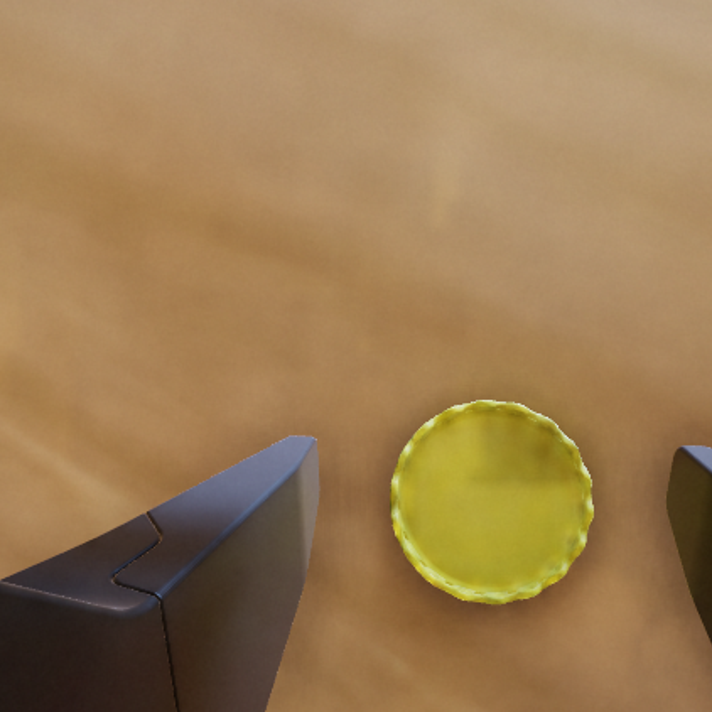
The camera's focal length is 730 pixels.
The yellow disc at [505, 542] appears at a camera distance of 11.3 cm.
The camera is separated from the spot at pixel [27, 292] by 13.5 cm.
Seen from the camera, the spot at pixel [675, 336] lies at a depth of 12.2 cm.
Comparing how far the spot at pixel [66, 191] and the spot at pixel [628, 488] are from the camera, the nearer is the spot at pixel [628, 488].
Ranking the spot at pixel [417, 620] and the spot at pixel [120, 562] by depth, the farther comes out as the spot at pixel [417, 620].
